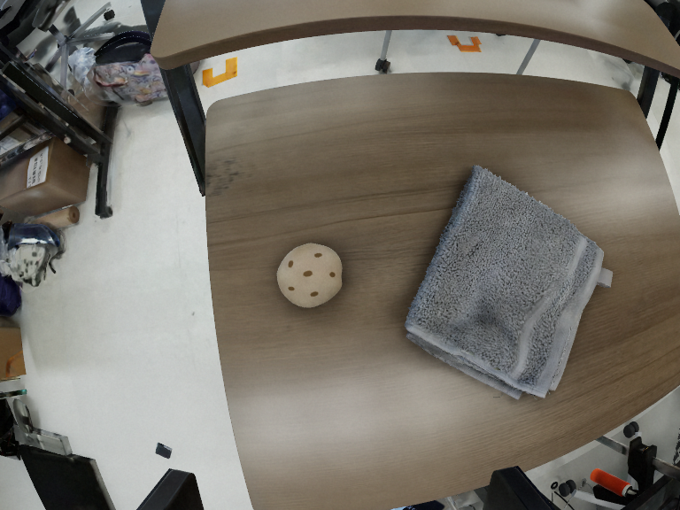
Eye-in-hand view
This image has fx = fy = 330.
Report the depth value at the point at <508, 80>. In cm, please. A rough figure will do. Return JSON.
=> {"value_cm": 32}
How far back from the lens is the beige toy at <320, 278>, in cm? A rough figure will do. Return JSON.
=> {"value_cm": 25}
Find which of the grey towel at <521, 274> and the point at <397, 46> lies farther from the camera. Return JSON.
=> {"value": "point at <397, 46>"}
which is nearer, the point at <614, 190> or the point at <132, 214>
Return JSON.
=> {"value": "point at <614, 190>"}
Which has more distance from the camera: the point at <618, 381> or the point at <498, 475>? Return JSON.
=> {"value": "point at <618, 381>"}
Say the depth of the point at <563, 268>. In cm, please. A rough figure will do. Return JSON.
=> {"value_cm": 26}
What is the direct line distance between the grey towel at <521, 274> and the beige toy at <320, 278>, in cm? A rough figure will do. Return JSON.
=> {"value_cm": 17}
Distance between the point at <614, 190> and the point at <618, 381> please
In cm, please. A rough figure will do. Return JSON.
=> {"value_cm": 23}
